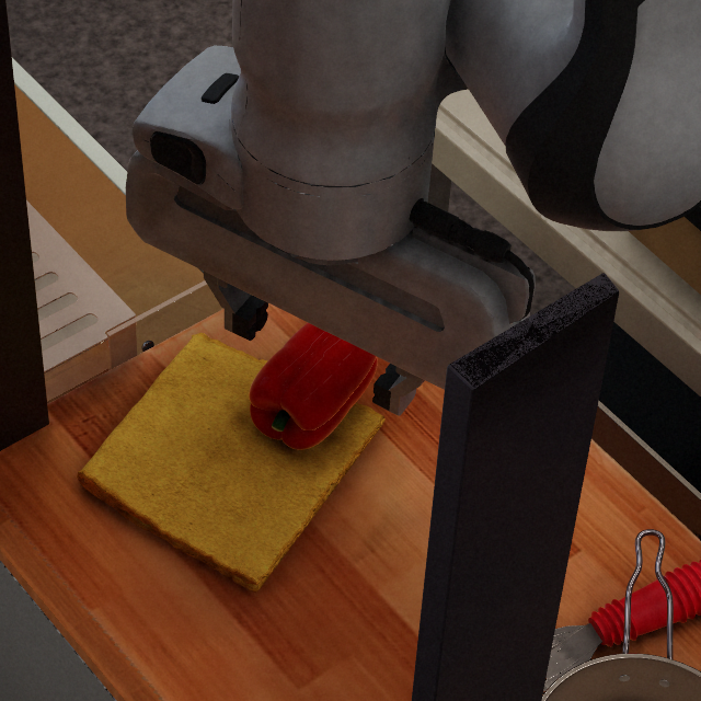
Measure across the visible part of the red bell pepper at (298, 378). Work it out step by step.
Real span ≈ 4.5 cm
Edge pixels: (271, 357), (344, 415)
Span in the image = sqrt((344 - 271)^2 + (415 - 357)^2) = 93 px
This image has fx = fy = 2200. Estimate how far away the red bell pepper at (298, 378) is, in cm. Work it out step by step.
Distance = focal length * real span / span in the image = 2200 * 4.5 / 93 = 106.5 cm
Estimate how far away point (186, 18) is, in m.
2.041
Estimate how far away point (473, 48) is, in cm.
88.5
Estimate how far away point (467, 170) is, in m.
1.292
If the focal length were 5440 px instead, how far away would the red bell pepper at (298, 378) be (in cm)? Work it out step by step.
Distance = focal length * real span / span in the image = 5440 * 4.5 / 93 = 263.2 cm
